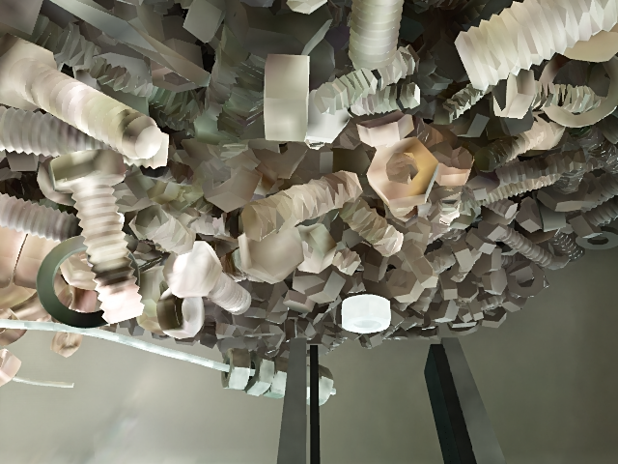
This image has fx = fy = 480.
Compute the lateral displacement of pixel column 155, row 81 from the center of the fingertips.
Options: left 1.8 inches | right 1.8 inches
left 1.8 inches
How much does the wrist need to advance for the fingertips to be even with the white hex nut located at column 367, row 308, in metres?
0.011 metres
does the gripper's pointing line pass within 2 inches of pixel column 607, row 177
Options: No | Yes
No
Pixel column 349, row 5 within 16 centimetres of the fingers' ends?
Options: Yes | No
Yes
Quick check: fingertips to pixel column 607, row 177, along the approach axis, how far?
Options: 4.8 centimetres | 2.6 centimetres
4.8 centimetres
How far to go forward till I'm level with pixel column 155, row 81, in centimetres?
1.2 centimetres
